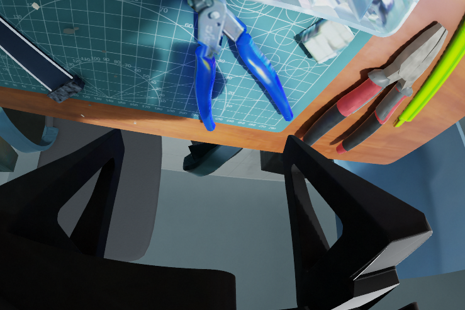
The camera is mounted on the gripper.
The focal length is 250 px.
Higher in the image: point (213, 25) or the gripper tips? Point (213, 25)
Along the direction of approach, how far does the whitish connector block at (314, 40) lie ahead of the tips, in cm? 3.5 centimetres
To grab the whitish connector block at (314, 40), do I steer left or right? Right
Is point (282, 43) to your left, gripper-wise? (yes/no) No
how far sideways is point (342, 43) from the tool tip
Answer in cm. Right: 7.7 centimetres
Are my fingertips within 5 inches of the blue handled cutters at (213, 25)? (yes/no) Yes
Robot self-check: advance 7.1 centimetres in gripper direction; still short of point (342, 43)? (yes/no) No
